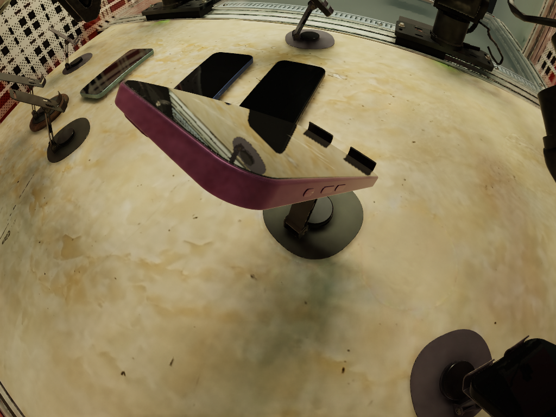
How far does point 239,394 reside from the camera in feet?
0.541

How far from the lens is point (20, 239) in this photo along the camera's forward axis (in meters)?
0.233

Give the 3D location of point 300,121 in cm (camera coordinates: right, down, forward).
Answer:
(2.5, -9.8, 29.5)

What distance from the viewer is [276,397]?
0.164 meters

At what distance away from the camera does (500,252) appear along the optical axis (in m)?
0.206

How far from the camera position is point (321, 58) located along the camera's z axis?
36.7 centimetres

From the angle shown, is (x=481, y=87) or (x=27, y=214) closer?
(x=27, y=214)

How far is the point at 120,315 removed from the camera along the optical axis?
7.65 inches

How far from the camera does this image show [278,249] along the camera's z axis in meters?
0.221

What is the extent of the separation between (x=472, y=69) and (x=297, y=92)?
1.214 feet

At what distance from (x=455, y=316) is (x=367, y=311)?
0.263 ft

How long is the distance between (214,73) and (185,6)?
34.6 centimetres

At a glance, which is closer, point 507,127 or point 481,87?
point 507,127

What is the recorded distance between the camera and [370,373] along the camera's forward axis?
168mm

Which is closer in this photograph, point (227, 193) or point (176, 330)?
point (227, 193)

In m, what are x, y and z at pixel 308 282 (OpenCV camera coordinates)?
(0.024, 0.057, 0.207)

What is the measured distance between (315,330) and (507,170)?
0.301 metres
